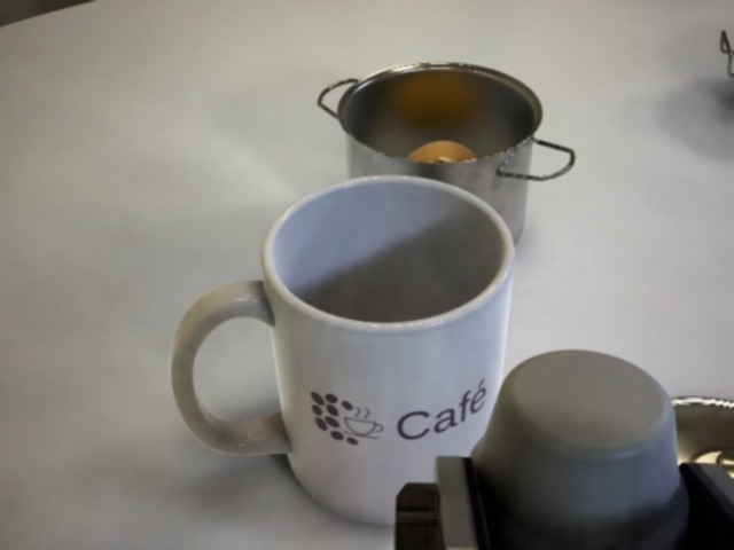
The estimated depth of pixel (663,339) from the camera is 387 mm.
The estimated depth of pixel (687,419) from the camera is 341 mm.
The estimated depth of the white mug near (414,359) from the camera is 263 mm.
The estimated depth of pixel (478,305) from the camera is 263 mm.
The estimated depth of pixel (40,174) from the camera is 505 mm.
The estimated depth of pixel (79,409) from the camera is 365 mm.
